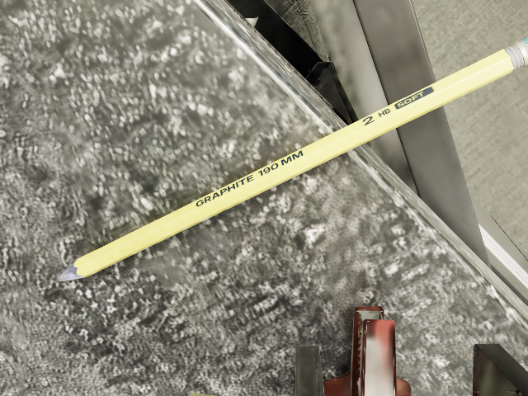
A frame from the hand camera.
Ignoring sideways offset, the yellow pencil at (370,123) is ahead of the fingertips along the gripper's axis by 1.1cm.
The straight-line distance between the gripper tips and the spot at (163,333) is 9.1cm.
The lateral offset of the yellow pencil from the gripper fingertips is 0.7cm to the left.
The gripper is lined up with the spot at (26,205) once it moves 12.4cm to the left and 4.7cm up.
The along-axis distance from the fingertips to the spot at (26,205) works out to 2.5cm.
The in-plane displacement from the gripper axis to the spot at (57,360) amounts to 12.5cm to the left and 1.9cm down.
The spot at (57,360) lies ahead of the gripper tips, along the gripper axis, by 4.5cm.
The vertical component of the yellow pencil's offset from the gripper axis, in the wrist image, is 7.5cm up.
